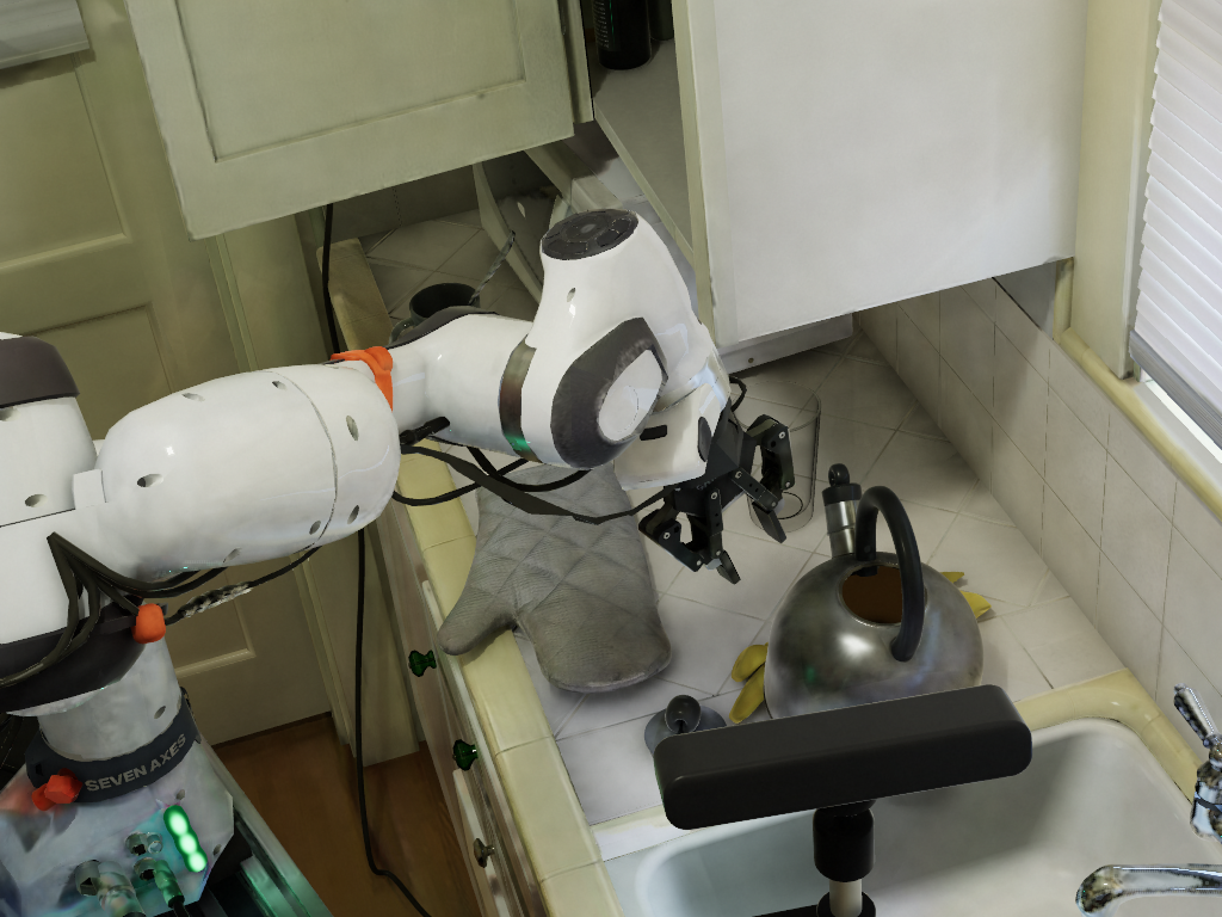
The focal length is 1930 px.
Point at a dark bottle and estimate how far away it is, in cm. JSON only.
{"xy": [631, 31], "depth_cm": 195.1}
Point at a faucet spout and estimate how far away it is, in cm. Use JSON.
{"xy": [1204, 879], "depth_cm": 130.0}
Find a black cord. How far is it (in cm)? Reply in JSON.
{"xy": [358, 727], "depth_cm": 274.5}
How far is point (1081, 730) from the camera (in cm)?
171.5
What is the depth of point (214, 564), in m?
1.078
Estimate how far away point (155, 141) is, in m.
2.452
